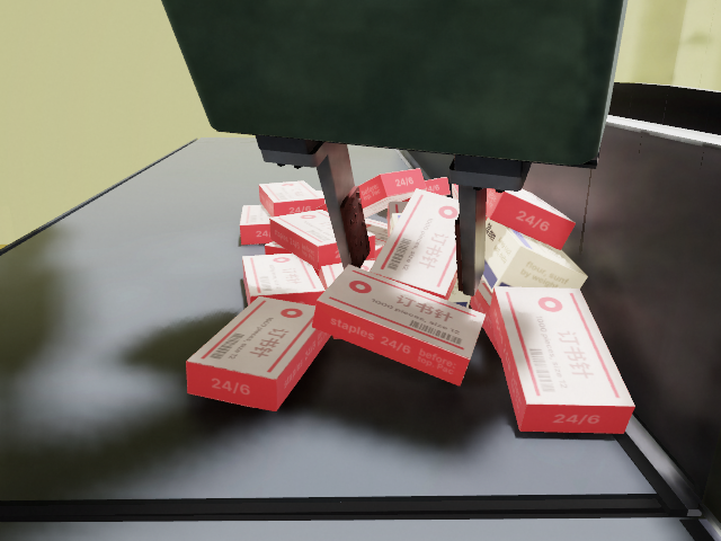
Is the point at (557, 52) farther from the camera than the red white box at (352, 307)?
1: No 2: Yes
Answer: 1: No
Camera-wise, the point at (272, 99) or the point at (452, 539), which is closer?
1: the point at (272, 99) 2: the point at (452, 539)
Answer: 2: the point at (452, 539)
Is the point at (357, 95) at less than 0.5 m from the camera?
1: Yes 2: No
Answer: 1: Yes
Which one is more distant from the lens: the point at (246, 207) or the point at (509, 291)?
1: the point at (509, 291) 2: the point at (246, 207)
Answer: 2: the point at (246, 207)
